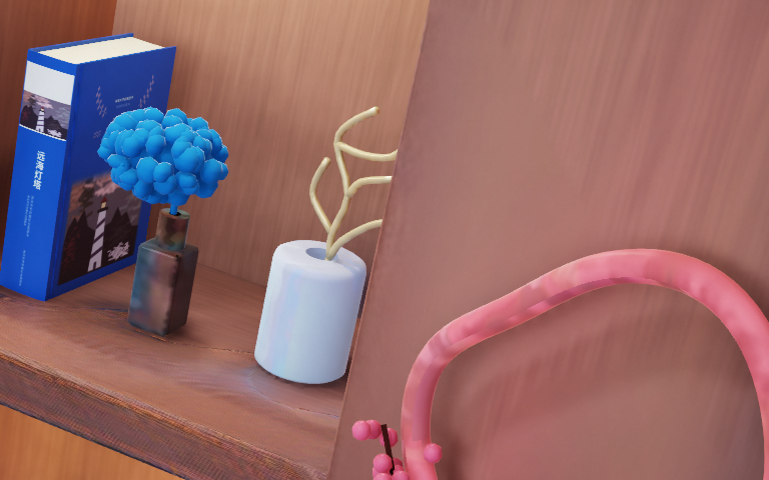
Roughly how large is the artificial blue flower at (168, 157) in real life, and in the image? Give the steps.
True size ≈ 9.9 cm
Edge pixels: (107, 127), (218, 181)
Apparent size = √((218 - 107)² + (181 - 127)²) = 123 px
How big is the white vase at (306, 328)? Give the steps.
True size ≈ 12.0 cm
Edge pixels: (296, 381), (324, 242)
Apparent size = √((324 - 296)² + (381 - 242)²) = 142 px
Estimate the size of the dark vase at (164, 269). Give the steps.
True size ≈ 10.4 cm
Edge pixels: (154, 333), (174, 215)
Apparent size = √((174 - 154)² + (333 - 215)²) = 120 px
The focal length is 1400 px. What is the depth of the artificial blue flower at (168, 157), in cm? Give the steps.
Distance from the camera = focal length × true size / apparent size = 1400 × 9.9 / 123 = 112.7 cm
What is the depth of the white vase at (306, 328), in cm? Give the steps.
Distance from the camera = focal length × true size / apparent size = 1400 × 12.0 / 142 = 118.3 cm
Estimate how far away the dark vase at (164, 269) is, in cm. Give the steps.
Distance from the camera = focal length × true size / apparent size = 1400 × 10.4 / 120 = 121.3 cm
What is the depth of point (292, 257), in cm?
114.5
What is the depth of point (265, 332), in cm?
116.4
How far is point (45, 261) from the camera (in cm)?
120.1
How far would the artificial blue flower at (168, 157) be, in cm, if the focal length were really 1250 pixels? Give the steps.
Distance from the camera = focal length × true size / apparent size = 1250 × 9.9 / 123 = 100.6 cm
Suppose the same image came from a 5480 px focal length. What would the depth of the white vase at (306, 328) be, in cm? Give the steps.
Distance from the camera = focal length × true size / apparent size = 5480 × 12.0 / 142 = 463.1 cm
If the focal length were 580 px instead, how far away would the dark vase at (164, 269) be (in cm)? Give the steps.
Distance from the camera = focal length × true size / apparent size = 580 × 10.4 / 120 = 50.3 cm
